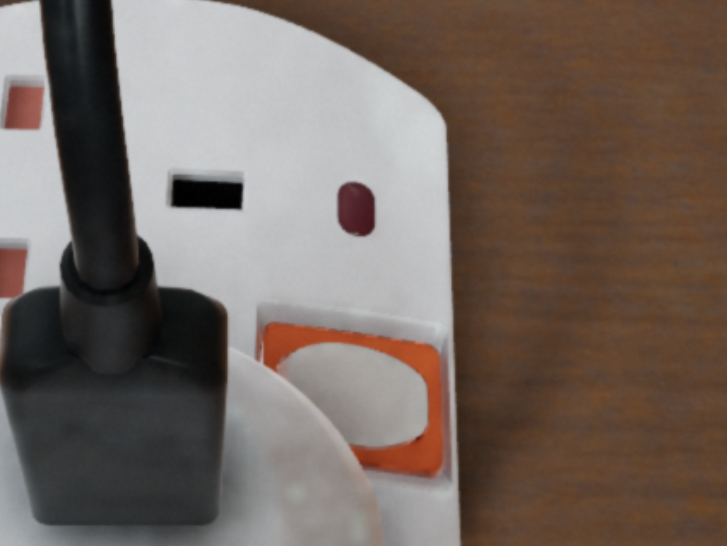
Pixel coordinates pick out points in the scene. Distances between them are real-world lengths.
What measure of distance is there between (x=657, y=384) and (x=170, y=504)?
0.101 metres

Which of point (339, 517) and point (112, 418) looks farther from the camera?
point (339, 517)

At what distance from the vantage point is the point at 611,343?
0.209 m

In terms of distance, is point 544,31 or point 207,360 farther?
point 544,31

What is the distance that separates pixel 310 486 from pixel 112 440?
2.8cm

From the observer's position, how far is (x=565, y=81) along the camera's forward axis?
0.748ft

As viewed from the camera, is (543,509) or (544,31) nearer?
(543,509)

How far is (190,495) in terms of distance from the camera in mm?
121

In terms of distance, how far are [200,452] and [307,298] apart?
0.065 metres

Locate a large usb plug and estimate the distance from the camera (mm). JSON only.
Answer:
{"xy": [147, 452], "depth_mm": 113}

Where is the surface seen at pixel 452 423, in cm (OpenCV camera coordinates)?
(1.0, 1.7, 17.7)

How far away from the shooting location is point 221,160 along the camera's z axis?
0.183 meters

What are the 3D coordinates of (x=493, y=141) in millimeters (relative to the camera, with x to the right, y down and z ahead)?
(18, -19, 222)

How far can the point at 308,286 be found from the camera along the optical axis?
0.178 meters

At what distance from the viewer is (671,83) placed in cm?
23.0

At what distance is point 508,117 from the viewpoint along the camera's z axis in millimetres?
224

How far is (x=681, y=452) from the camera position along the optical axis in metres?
0.203

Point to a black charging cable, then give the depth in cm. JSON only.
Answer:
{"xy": [79, 74], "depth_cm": 8.4}

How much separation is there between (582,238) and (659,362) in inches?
0.80
